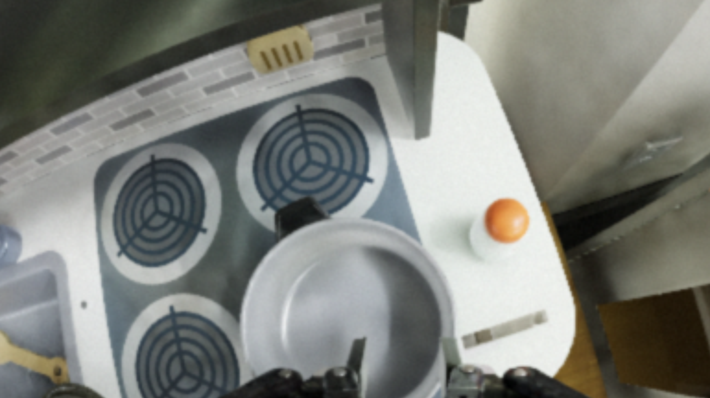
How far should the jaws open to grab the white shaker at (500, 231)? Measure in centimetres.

Somewhere near 3.0 cm.

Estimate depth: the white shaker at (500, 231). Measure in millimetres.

Depth: 264 mm.

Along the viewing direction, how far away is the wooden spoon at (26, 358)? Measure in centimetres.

34.9 cm or so.

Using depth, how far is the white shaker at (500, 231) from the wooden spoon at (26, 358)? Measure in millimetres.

It comes to 483 mm.

